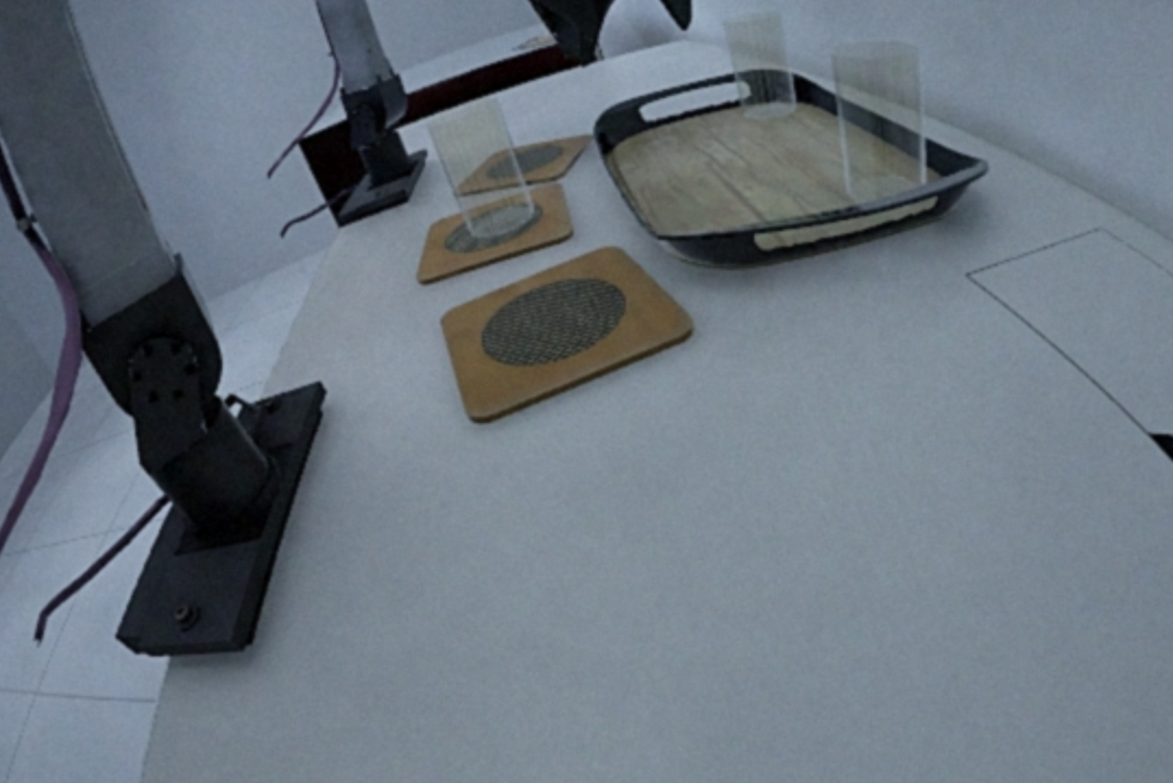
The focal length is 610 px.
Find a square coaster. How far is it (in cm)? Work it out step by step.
Pixel: (550, 343)
Edge pixels: (453, 372), (660, 287)
Span in pixels = √((660 − 453)² + (372 − 287)²) = 224 px
Actual span ≈ 14.8 cm
Distance = focal length × actual span / span in pixels = 610 × 14.8 / 224 = 40.3 cm
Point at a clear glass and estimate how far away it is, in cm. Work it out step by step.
Pixel: (478, 175)
Edge pixels: (449, 180), (516, 158)
Span in pixels = √((516 − 449)² + (180 − 158)²) = 71 px
Actual span ≈ 6.4 cm
Distance = focal length × actual span / span in pixels = 610 × 6.4 / 71 = 55.0 cm
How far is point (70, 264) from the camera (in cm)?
21.9
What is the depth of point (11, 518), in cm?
16.5
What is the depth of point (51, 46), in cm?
17.9
